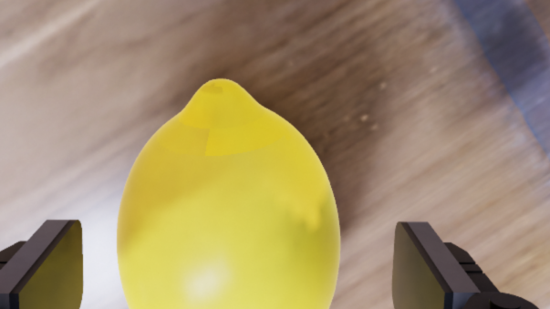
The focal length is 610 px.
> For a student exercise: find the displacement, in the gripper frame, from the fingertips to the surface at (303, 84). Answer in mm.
right: 19 mm, up: 34 mm, forward: 46 mm
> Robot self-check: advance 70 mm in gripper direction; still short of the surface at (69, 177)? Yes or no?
no
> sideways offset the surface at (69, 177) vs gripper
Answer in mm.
left: 54 mm
